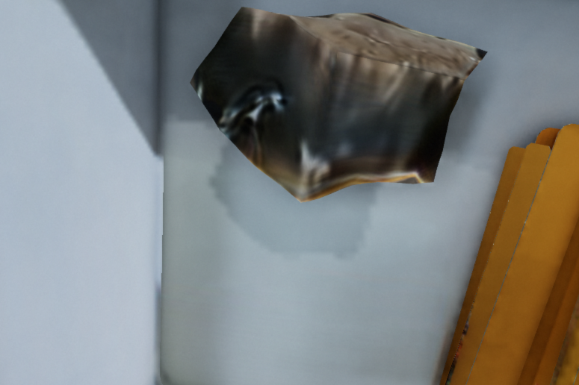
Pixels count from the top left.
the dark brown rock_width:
6.3 cm.
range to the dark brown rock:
9.2 cm.
